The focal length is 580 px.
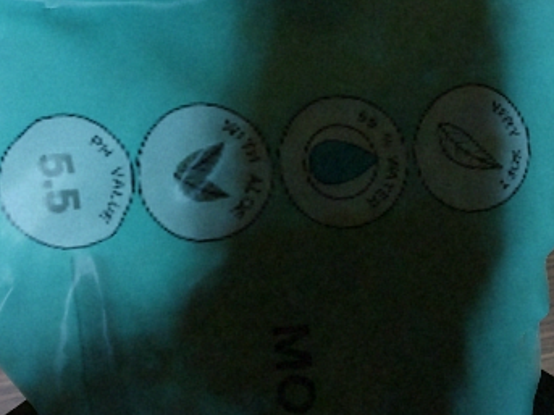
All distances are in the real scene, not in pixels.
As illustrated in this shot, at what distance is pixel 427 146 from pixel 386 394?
2.9cm

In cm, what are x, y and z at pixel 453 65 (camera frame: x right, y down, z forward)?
(2.0, -1.6, 6.2)

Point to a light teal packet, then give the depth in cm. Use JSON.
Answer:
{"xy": [109, 213], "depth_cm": 6.3}

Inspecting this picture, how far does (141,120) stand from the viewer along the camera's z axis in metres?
0.062

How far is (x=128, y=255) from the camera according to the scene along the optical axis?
63 millimetres

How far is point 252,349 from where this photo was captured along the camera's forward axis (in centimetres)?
6.3

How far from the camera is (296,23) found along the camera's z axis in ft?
0.214

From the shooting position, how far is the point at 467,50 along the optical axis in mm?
63

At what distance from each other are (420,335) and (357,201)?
0.018 m

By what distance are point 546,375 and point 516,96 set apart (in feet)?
0.140

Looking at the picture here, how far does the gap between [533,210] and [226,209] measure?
35 millimetres

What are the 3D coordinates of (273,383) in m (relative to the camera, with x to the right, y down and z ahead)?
(0.000, 0.019, 0.065)

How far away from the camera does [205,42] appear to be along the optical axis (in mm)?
65

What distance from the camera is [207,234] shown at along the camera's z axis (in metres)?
0.061

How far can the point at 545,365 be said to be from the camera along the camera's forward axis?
0.629 ft
